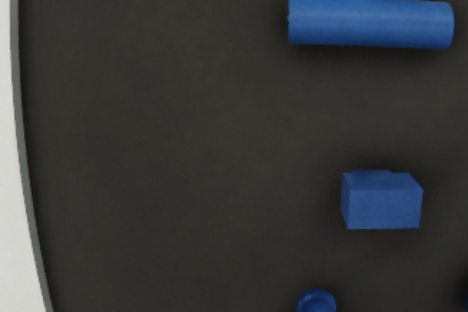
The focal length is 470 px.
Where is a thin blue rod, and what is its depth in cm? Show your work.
Position in the image: (398, 26)
Endpoints: (287, 19), (453, 25)
Size in the image = sqrt((453 - 287)**2 + (25 - 19)**2) = 166 px
Real size ~ 4.9 cm
Depth = focal length * real size / size in the image = 470 * 4.9 / 166 = 13.9 cm
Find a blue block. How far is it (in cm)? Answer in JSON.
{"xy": [371, 195], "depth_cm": 12.8}
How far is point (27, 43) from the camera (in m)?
0.148
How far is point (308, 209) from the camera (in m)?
0.157
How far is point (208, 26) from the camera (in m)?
0.147
